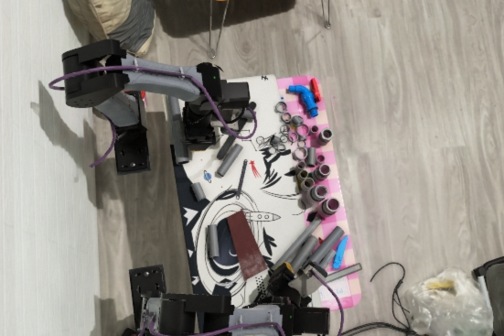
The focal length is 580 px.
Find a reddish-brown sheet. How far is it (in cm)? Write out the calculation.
Pixel: (242, 233)
Edges: (230, 215), (256, 274)
Size in the image = √((256 − 230)² + (274 − 215)²) = 64 px
True size ≈ 15.6 cm
Depth = focal length × true size / size in the image = 580 × 15.6 / 64 = 141.4 cm
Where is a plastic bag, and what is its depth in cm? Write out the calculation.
Pixel: (444, 312)
Edges: (414, 330), (483, 295)
Size in the image = √((483 − 414)² + (330 − 295)²) = 77 px
True size ≈ 24.1 cm
Depth = focal length × true size / size in the image = 580 × 24.1 / 77 = 181.5 cm
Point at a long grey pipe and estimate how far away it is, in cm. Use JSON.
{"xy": [316, 254], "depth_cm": 141.3}
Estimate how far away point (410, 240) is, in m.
1.80
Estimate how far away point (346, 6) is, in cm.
193.7
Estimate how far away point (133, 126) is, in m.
1.28
